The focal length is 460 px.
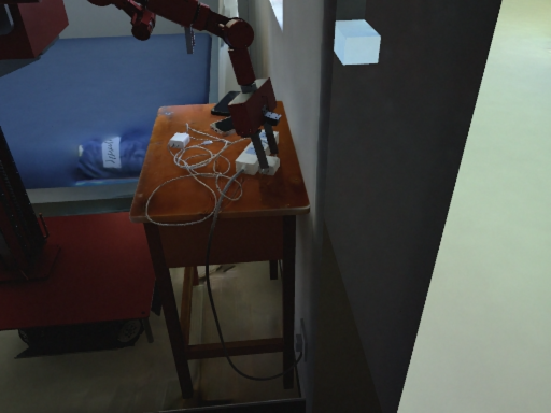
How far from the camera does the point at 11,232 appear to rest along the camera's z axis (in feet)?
4.733

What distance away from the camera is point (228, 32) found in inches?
35.68

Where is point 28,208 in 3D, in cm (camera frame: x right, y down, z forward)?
(-82.1, 0.5, 154.0)

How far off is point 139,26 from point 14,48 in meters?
0.568

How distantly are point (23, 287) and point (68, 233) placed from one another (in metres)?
0.283

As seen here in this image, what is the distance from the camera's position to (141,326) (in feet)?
5.396

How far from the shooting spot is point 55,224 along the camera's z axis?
180.0 centimetres

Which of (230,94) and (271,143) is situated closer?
(271,143)

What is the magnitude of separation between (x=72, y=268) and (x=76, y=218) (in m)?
0.295

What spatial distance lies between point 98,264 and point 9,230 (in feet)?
0.987

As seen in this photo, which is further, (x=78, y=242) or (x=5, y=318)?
(x=78, y=242)

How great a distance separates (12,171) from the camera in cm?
145.6

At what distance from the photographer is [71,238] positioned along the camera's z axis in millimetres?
1729

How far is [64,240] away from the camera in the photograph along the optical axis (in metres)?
1.720

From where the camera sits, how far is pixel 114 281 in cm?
154.3

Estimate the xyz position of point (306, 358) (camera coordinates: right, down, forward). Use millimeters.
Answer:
(85, 423, 1288)
